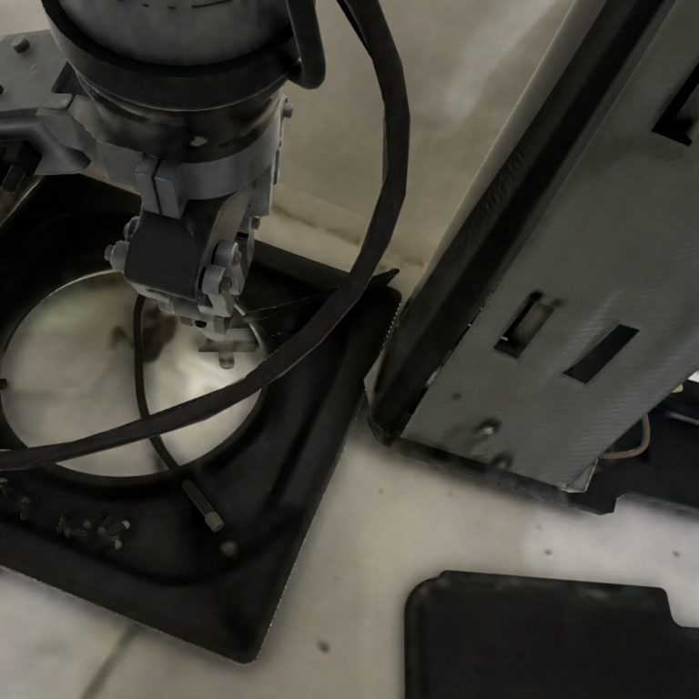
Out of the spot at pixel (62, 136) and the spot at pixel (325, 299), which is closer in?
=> spot at pixel (62, 136)
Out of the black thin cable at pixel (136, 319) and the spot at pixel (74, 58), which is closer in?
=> spot at pixel (74, 58)
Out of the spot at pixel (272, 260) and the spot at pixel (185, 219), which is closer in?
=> spot at pixel (185, 219)
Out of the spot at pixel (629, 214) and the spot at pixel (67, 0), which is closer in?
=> spot at pixel (67, 0)
